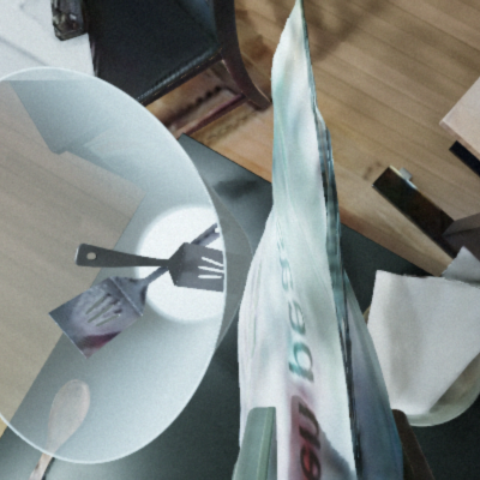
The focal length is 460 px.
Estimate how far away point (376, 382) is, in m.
0.080
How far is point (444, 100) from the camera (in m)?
1.400
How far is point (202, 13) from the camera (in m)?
0.958
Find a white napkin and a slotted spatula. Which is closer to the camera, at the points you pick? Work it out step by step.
White napkin: at (431, 312), depth ≈ 55.9 cm
Slotted spatula: at (127, 305), depth ≈ 48.7 cm
Comparison: 48.7 < 55.9
Closer to the camera: slotted spatula
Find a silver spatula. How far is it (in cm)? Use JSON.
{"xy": [184, 276], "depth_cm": 55.4}
